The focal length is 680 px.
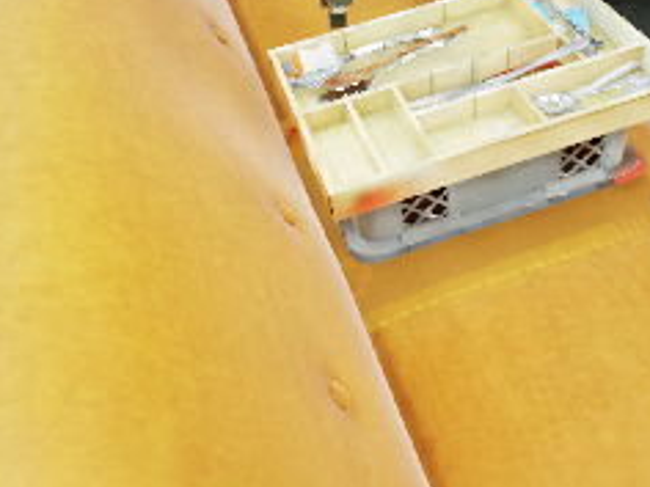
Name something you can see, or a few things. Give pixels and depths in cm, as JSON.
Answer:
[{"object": "wooden cutlery tray", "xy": [373, 152], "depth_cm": 76.8}]

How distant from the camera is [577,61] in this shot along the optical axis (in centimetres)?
81.5

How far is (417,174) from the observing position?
75.0 centimetres

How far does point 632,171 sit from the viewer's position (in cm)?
88.2

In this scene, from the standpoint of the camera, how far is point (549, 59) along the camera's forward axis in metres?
0.826

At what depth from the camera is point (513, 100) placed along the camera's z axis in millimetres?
816

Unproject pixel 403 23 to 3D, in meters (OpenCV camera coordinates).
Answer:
(0.114, -0.318, 0.946)

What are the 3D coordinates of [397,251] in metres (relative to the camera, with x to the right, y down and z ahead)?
(0.096, 0.007, 0.871)

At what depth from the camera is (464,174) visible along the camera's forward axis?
2.534 ft

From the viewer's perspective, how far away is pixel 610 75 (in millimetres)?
821

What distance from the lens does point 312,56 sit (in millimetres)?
886
